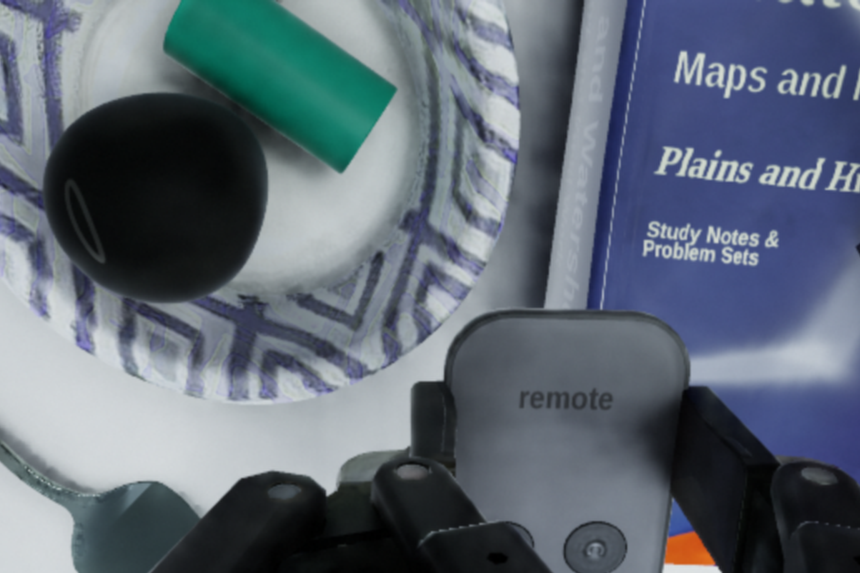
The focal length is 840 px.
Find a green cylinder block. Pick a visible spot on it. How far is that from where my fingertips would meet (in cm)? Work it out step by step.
Where the fingertips would meet: at (555, 417), depth ≈ 17.2 cm
Green cylinder block: at (343, 94), depth ≈ 22.2 cm
Ahead = object depth - fingertip depth = 22.2 - 17.2 = 5.0 cm
Right of the fingertips ≈ -4.7 cm
Down from the fingertips ≈ -8.0 cm
Total distance = sqrt(ahead^2 + right^2 + down^2) = sqrt(5.0^2 + (-4.7)^2 + (-8.0)^2) = 10.5 cm
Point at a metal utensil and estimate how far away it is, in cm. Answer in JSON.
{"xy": [112, 527], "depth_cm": 28.8}
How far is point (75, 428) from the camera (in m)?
0.279
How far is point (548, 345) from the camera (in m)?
0.159
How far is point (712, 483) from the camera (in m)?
0.146
